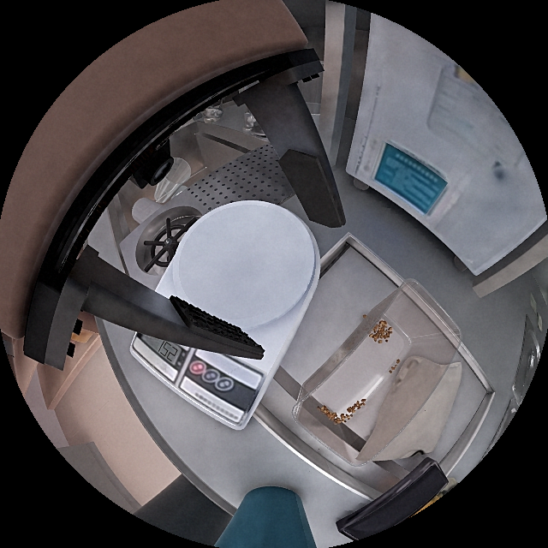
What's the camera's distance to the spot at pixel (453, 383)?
Approximately 13.9 cm
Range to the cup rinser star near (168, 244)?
Approximately 24.4 cm
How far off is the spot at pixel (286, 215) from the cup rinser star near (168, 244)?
Approximately 17.2 cm
